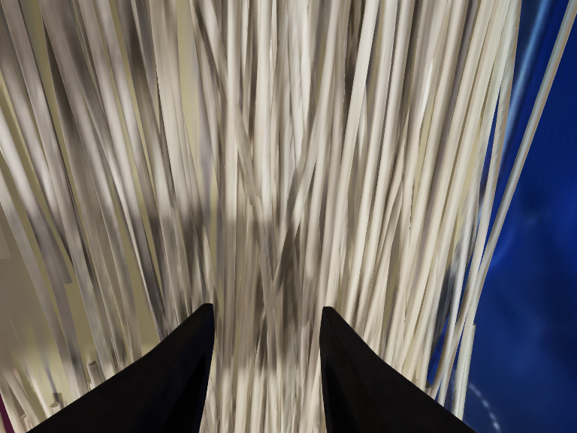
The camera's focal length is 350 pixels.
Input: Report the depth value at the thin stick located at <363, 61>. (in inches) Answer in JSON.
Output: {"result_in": 3.6}
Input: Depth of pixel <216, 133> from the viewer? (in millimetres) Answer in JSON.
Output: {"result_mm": 102}
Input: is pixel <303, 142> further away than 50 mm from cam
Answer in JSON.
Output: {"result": true}
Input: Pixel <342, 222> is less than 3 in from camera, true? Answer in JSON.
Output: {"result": false}
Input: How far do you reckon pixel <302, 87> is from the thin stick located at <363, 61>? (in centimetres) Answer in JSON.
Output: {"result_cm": 1.7}
